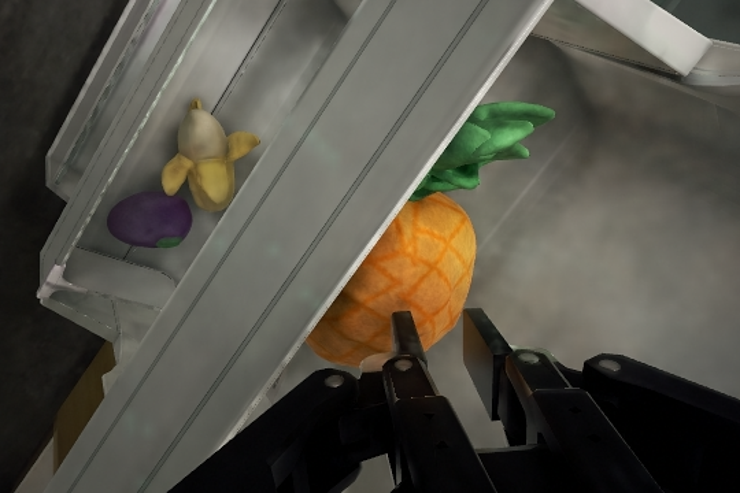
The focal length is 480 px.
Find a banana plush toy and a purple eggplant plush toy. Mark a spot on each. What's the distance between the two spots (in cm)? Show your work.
Banana plush toy: pixel (202, 158), depth: about 49.5 cm
Purple eggplant plush toy: pixel (158, 215), depth: about 49.7 cm
Offset in the image plane: about 7.5 cm
Depth offset = 49.7 - 49.5 = 0.2 cm
Total distance = sqrt(offset in the image plane^2 + depth offset^2) = sqrt(7.5^2 + 0.2^2) = 7.5 cm
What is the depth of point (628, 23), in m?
0.158
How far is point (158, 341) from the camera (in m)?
0.232
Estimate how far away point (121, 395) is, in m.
0.240
